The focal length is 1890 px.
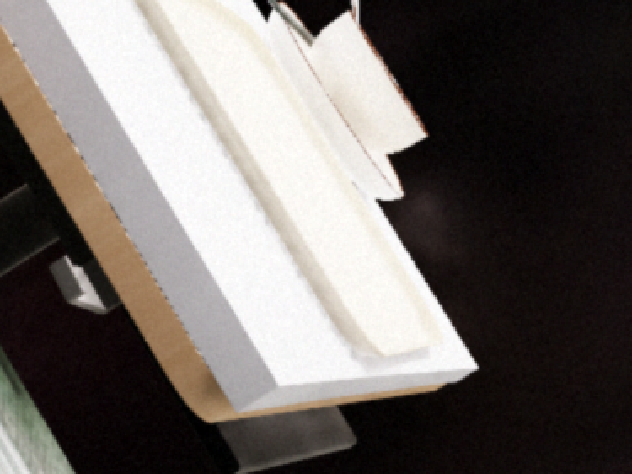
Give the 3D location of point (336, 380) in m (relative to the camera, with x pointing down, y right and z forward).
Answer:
(0.070, 0.010, 0.929)

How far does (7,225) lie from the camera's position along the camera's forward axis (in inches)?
61.93

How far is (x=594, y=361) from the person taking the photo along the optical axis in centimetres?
230.5

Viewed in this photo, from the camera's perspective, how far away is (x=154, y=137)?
0.86 m

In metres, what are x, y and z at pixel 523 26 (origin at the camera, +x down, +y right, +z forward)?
(-0.262, 0.257, 2.343)

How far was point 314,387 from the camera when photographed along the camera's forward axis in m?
0.89

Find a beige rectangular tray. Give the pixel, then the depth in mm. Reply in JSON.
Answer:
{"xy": [236, 88], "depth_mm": 1198}

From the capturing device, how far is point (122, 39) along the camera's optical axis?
93.8 cm

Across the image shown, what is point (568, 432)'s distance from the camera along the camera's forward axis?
2.32 meters

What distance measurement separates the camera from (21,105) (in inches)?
32.42

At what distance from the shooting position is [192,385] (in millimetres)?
804

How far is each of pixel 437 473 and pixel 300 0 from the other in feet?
2.02
